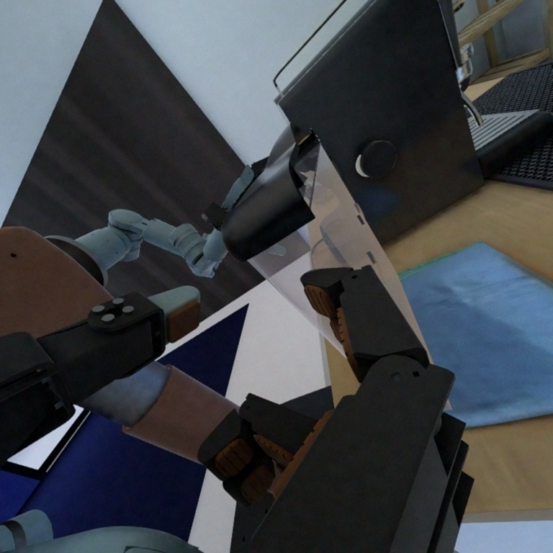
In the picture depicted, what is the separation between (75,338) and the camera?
7.8 cm

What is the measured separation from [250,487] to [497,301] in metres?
0.27

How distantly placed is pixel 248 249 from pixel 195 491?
1.81m

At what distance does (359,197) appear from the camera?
341 millimetres

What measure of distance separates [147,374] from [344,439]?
0.57 meters

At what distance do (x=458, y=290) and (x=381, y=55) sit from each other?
11.27 inches

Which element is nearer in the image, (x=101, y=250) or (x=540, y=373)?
(x=540, y=373)

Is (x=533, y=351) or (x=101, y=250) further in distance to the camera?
(x=101, y=250)

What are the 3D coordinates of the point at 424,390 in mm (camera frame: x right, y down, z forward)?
(30, 23, 43)

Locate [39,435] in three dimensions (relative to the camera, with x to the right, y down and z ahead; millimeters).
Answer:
(-80, 54, 73)

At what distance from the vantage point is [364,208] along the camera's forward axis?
35.0 cm

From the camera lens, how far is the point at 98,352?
7.7 centimetres

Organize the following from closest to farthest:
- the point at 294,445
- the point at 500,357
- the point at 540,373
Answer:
the point at 294,445 → the point at 540,373 → the point at 500,357

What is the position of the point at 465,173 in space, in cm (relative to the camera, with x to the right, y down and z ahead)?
(28.0, -15.3, 31.8)

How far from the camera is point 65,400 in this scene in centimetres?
7.5

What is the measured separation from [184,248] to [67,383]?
1.437 ft

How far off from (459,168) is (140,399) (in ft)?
2.34

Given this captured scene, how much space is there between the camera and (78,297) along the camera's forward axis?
1.411 feet

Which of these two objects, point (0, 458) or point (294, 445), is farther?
point (294, 445)

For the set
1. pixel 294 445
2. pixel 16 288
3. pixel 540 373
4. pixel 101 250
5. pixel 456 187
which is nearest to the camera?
pixel 294 445

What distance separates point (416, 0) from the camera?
22.6 cm

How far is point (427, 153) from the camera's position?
1.001ft

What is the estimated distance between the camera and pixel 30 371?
2.44 inches
